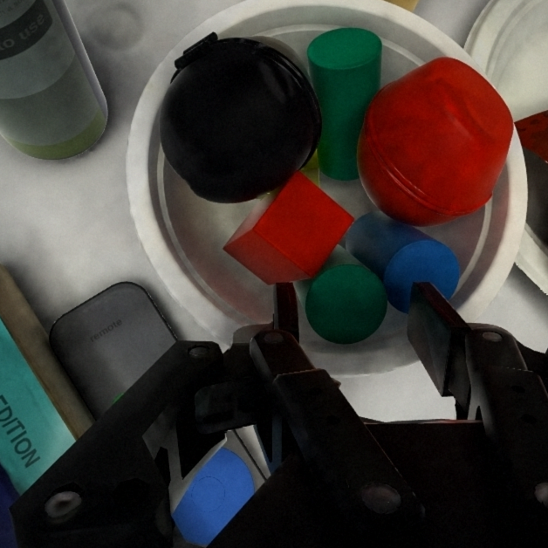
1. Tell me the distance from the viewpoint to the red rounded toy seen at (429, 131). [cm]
I'd estimate 16.8 cm.
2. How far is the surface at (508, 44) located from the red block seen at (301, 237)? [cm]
Approximately 18.2 cm.
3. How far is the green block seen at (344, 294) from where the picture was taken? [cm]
Maybe 17.3 cm.
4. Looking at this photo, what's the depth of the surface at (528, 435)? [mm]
I'd estimate 82 mm.
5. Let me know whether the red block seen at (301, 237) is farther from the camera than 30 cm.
no
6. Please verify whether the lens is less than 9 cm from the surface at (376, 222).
no
